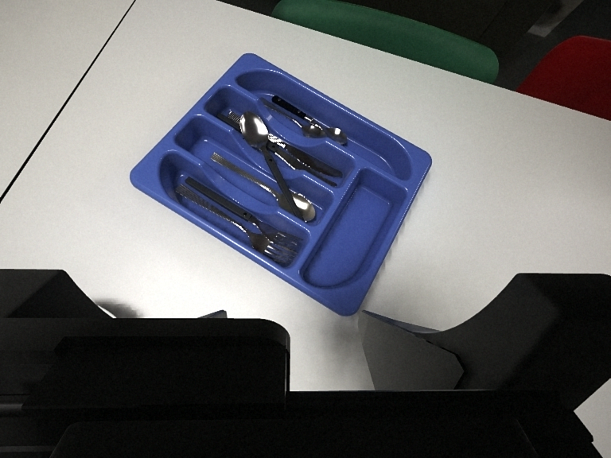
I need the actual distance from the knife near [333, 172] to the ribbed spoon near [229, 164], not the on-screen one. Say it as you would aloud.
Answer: One hundred sixty-three millimetres.
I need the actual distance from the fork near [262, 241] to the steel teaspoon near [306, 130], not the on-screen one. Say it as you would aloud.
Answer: Two hundred five millimetres.
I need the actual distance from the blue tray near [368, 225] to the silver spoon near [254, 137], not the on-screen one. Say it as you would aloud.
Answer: Two hundred twenty-five millimetres.
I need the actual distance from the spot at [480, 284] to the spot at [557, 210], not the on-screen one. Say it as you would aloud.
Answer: Two hundred fourteen millimetres.
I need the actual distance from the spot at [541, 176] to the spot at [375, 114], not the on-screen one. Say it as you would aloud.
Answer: Three hundred seventeen millimetres.
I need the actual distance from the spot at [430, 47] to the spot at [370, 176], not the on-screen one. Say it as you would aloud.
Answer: Three hundred sixty-five millimetres.
